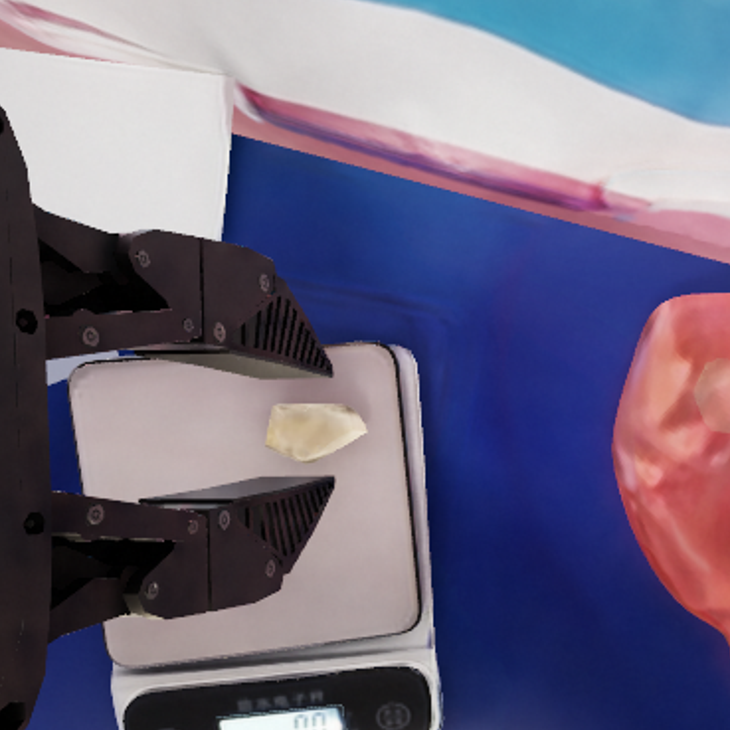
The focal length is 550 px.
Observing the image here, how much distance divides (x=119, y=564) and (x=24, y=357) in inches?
2.38

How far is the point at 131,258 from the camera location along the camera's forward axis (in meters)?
0.124

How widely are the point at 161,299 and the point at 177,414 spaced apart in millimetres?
124

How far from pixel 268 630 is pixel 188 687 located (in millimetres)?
46

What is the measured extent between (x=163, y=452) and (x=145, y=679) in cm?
9.8

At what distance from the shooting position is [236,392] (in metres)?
0.244

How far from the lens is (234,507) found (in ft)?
0.482

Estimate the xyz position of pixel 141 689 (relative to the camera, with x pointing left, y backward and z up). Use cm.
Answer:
(8.7, -24.8, -14.1)

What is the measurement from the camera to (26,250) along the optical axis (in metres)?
0.083

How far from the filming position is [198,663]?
0.807 ft

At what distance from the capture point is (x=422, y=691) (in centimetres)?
22.8

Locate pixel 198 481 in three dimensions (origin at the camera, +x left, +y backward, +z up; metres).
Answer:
(0.059, -0.242, -0.052)

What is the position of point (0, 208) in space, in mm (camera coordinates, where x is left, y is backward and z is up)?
(38, -81, 16)

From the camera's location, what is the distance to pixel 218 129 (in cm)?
30.0

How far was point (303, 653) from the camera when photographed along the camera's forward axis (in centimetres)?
23.8

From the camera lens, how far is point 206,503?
14.9 cm
